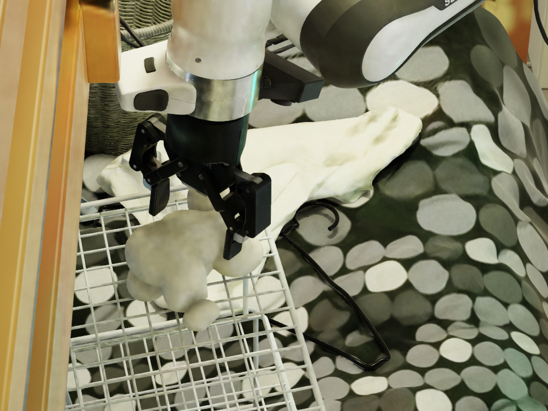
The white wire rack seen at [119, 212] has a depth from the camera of 1.93 m.
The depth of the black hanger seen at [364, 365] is 2.23 m.
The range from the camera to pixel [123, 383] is 2.24 m.
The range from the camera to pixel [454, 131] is 2.57 m.
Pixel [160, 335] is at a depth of 2.06 m.
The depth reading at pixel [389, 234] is 2.42 m.
